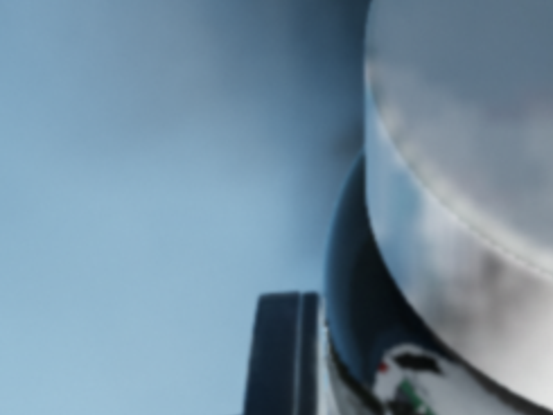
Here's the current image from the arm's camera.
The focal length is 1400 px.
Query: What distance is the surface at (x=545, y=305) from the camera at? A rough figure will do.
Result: approximately 10 cm
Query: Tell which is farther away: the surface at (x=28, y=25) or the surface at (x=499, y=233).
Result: the surface at (x=28, y=25)
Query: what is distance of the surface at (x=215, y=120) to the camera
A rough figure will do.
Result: approximately 17 cm
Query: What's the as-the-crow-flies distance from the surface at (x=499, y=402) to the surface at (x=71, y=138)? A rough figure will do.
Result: approximately 7 cm
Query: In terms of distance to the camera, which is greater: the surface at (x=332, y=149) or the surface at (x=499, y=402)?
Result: the surface at (x=332, y=149)
